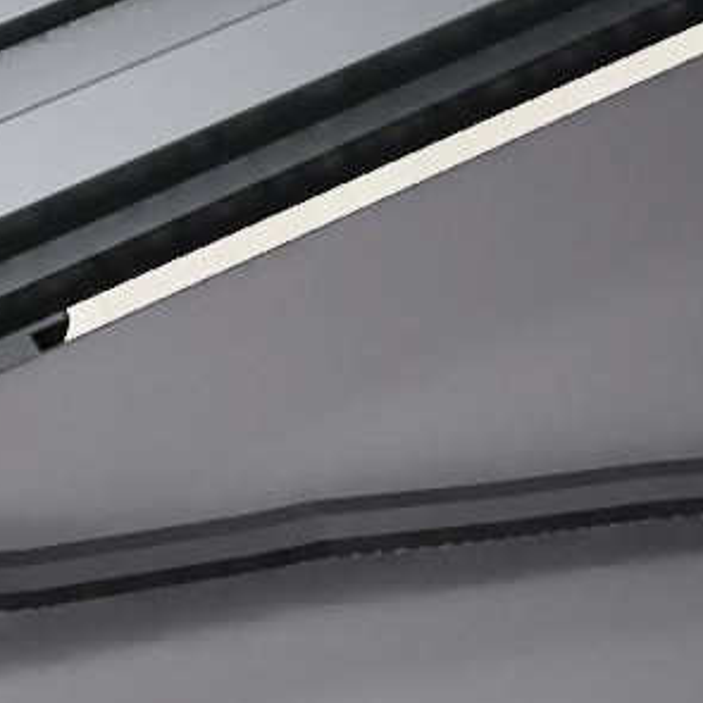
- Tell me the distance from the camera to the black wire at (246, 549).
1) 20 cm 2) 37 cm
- 2
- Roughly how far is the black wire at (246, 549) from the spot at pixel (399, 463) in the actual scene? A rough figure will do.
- 3 cm
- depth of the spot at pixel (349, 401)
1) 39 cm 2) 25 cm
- 1
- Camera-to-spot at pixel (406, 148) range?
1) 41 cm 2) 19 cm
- 1
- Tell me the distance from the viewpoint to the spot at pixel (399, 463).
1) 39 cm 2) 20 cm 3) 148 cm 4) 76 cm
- 1
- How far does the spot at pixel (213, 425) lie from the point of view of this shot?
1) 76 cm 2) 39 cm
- 2
